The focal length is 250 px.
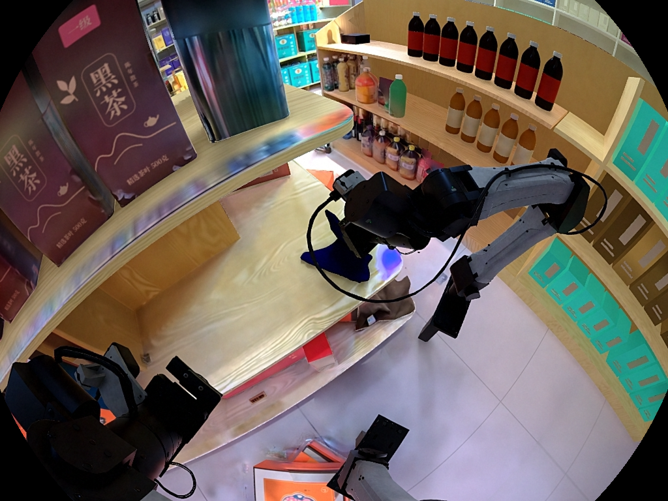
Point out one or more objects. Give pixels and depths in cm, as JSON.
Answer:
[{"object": "dark tea tin", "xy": [241, 33], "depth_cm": 17.4}, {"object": "bottle", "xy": [503, 76], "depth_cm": 59.1}, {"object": "maroon tea pack", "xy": [136, 98], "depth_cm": 15.8}, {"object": "shelf board", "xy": [57, 291], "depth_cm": 15.8}]

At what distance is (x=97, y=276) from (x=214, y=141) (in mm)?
207

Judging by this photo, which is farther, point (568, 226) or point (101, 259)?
point (568, 226)

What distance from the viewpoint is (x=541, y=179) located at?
0.251 meters

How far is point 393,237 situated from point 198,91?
311 millimetres

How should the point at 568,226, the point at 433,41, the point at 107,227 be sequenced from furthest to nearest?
the point at 433,41 → the point at 568,226 → the point at 107,227

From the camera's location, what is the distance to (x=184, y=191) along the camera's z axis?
8.48 inches

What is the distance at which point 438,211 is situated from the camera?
0.283 meters

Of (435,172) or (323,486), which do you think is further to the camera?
(323,486)

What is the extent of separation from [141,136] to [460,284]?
0.591 m

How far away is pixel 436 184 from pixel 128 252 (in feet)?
1.179

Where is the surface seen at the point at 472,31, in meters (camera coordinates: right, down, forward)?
(0.515, -0.814, 0.567)

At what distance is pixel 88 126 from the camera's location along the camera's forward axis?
0.138 meters

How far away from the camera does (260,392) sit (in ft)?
2.406

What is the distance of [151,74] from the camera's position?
15.3cm

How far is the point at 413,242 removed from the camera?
0.326m

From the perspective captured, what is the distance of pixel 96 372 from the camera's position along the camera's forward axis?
0.504ft

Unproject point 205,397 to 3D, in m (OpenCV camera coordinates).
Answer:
(-0.133, 0.152, 0.203)
